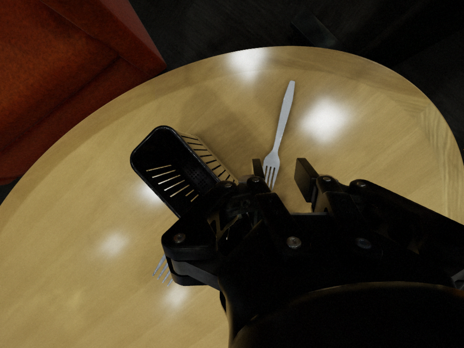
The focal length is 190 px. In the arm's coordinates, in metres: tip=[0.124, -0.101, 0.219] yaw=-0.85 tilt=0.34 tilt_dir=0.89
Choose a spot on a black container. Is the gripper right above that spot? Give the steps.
Black container: pixel (156, 156)
Going straight down, the gripper lands at: (266, 157)
Gap right in the image ≈ -0.149 m
Gap up in the image ≈ 0.008 m
Image right, in the arm's axes = (cos(yaw), sin(yaw)) = (cos(-0.85), sin(-0.85)) = (0.660, -0.751)
Image up, in the arm's axes = (-sin(yaw), cos(yaw)) = (0.751, 0.660)
Move = gap right · image right + gap up · image up = -0.149 · (0.660, -0.751) + 0.008 · (0.751, 0.660) = (-0.092, 0.117) m
Goal = tip + move = (0.124, -0.101) + (-0.092, 0.117) = (0.032, 0.016) m
Length of the move = √((-0.092)² + 0.117²) = 0.149 m
Lined up (within 0.02 m)? 0.149 ≥ 0.02, so no
